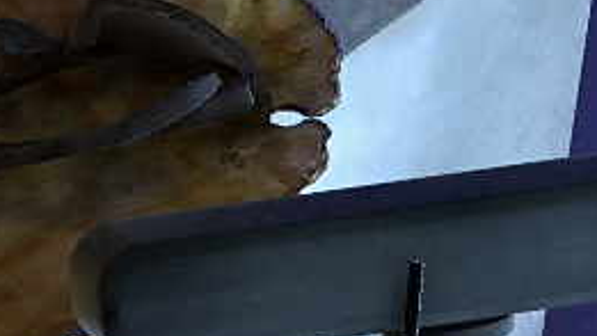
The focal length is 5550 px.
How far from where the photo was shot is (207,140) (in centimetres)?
185.4

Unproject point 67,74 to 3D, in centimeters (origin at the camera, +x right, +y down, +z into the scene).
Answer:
(-7.9, -3.2, 189.7)

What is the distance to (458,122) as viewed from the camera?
203.5 cm

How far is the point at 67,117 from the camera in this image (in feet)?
6.19

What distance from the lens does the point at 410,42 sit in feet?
6.44

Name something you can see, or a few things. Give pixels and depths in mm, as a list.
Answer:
- sunglasses (136, 26): 1873 mm

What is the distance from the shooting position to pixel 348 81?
1947mm

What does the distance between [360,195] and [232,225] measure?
0.04m

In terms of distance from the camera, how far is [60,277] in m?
1.84

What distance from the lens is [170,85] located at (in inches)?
74.11

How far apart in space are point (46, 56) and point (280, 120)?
9.3cm

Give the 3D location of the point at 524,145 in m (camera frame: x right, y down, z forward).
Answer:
(0.085, -0.009, 2.090)

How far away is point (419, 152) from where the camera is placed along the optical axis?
2026 mm
